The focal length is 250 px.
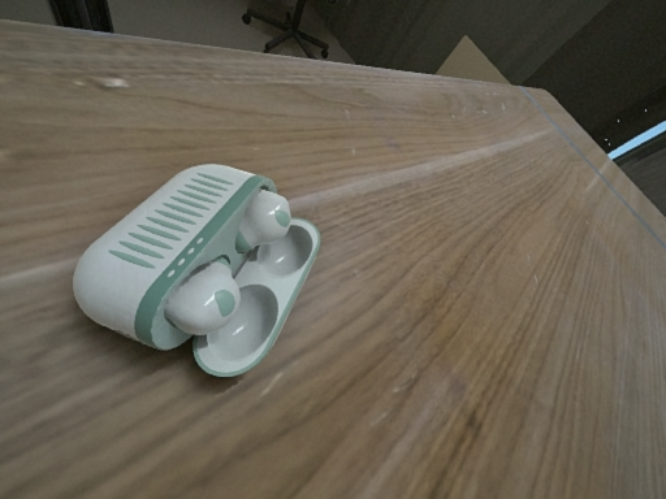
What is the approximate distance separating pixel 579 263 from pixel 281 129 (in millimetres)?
286

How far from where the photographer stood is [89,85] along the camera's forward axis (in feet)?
0.333

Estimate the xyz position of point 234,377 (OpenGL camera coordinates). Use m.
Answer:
(-0.031, -0.040, -0.079)

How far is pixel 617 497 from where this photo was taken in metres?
0.127

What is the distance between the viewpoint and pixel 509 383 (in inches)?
5.09

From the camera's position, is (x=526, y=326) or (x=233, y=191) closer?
(x=233, y=191)

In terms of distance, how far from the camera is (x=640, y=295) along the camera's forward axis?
0.269 meters

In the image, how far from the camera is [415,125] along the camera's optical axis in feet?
0.704

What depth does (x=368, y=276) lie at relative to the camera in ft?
0.395

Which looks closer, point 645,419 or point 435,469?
point 435,469

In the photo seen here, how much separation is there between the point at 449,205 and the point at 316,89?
0.401 feet

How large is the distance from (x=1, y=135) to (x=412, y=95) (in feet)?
0.870

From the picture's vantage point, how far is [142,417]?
0.067 m

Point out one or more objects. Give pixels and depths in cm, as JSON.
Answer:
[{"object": "white earbud case", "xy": [172, 218], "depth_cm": 6.9}]

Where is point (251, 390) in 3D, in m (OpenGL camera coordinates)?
(-0.025, -0.044, -0.080)

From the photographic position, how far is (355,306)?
11.0cm

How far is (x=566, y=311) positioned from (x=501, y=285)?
69mm

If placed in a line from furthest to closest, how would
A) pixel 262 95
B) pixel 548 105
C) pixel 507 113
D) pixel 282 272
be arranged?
pixel 548 105
pixel 507 113
pixel 262 95
pixel 282 272
